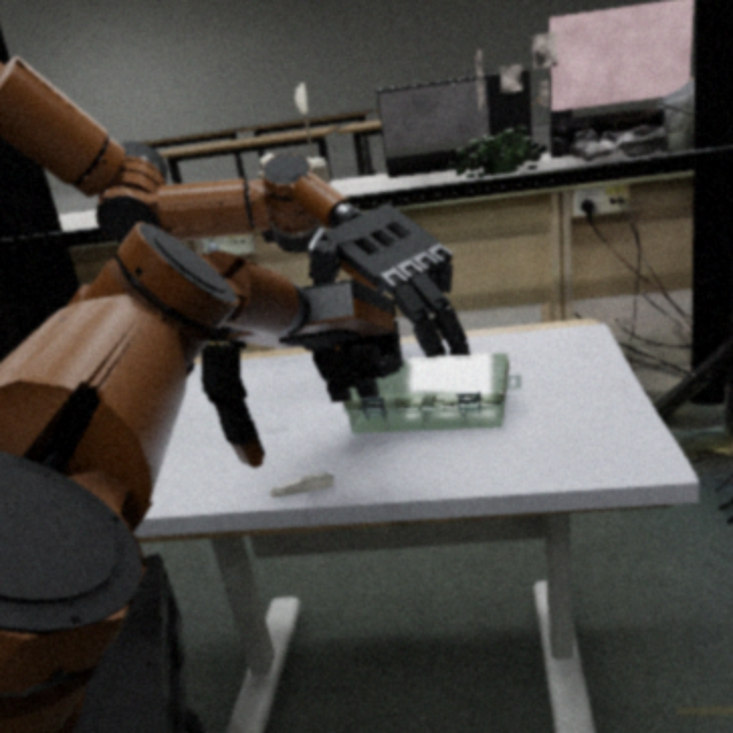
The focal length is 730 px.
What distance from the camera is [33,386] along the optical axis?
29.2cm

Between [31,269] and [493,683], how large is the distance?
1617 mm

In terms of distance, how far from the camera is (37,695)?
0.237 m

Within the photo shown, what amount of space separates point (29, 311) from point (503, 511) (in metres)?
1.789

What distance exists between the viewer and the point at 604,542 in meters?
1.657

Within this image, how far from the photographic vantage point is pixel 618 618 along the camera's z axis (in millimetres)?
1409

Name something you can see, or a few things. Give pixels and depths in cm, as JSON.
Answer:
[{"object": "clear compartment organizer box", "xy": [431, 388], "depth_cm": 88.8}]

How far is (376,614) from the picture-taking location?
1542 mm

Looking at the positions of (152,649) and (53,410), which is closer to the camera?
(53,410)

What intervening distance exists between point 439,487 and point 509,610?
864mm

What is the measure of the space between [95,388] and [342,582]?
1.454 m

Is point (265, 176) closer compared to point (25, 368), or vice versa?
point (25, 368)

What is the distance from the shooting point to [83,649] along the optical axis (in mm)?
232

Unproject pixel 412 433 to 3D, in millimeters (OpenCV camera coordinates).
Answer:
(58, 84, 885)

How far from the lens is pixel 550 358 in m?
1.047

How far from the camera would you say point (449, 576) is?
162.9 cm

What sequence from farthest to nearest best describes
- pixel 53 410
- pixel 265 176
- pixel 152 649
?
pixel 265 176
pixel 152 649
pixel 53 410

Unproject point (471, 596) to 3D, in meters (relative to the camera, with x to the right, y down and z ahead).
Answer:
(0.233, 0.511, 1.549)
